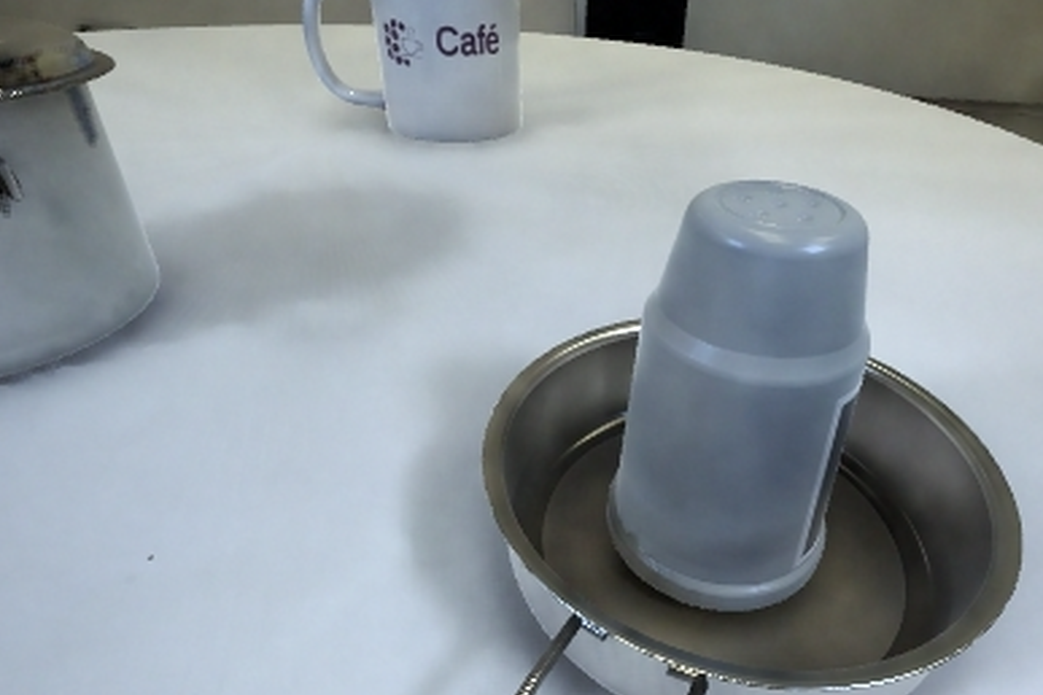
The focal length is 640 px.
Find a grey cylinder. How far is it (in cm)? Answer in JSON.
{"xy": [785, 335], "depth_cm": 9.3}
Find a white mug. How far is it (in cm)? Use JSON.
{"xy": [432, 4], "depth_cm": 32.9}
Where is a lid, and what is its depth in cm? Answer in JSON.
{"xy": [14, 65], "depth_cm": 15.4}
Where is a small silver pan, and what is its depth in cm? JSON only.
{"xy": [812, 658], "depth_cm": 11.7}
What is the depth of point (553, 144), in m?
0.378
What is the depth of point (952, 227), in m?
0.297
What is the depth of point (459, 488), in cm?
14.9
